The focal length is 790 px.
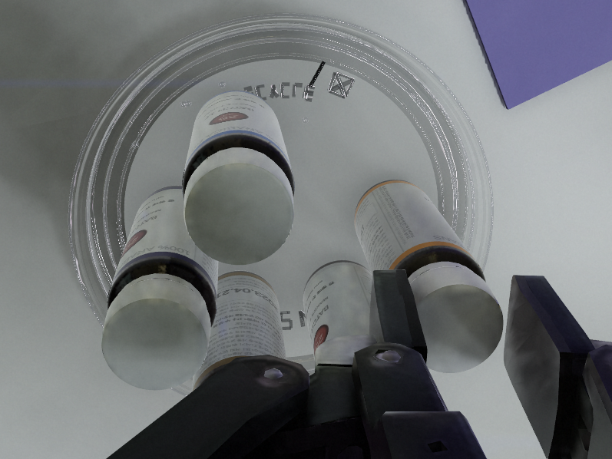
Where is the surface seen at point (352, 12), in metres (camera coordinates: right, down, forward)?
(0.013, -0.061, 0.220)

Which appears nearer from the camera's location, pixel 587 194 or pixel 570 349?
pixel 570 349

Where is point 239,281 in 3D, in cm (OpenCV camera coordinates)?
(-1.9, 1.5, 22.9)

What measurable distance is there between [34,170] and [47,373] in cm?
6.6

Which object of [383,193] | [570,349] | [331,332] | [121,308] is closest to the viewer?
[570,349]

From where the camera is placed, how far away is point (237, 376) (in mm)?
118

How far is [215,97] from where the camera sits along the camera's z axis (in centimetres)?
21.5

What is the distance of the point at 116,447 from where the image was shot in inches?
10.23

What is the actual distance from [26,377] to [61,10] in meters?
0.113

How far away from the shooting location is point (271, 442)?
0.115 m

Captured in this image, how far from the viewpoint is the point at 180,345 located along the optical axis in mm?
160

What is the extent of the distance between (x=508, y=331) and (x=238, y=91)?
0.100 metres

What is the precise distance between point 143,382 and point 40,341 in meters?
0.096

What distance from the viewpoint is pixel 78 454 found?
0.851 feet

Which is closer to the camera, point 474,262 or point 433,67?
point 474,262

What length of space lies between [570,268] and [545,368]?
122mm

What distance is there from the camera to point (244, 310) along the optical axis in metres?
0.211

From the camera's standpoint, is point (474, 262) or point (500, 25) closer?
point (474, 262)

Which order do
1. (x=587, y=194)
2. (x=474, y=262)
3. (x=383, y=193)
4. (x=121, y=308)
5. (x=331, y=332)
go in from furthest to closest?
1. (x=587, y=194)
2. (x=383, y=193)
3. (x=331, y=332)
4. (x=474, y=262)
5. (x=121, y=308)

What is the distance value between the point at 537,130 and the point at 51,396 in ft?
0.568

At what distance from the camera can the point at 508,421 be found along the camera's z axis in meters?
0.271

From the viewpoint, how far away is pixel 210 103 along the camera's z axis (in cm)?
21.0

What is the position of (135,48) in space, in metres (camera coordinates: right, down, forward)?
(-0.047, -0.050, 0.218)
